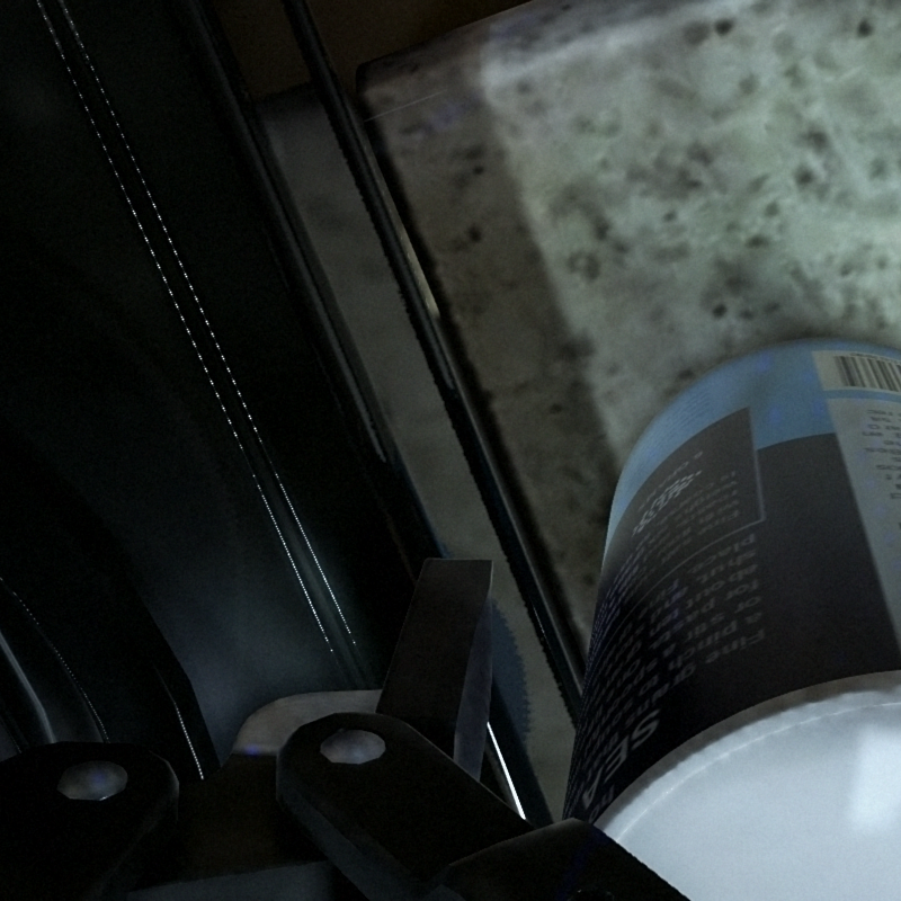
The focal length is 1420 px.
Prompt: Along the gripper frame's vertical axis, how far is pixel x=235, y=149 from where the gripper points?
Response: 5.0 centimeters up.

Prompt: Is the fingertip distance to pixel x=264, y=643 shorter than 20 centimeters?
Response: Yes.

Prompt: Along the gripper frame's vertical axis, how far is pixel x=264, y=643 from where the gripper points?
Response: 3.1 centimeters down.

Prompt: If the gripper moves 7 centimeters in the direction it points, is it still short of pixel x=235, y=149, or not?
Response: No.

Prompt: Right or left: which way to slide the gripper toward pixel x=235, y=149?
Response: left

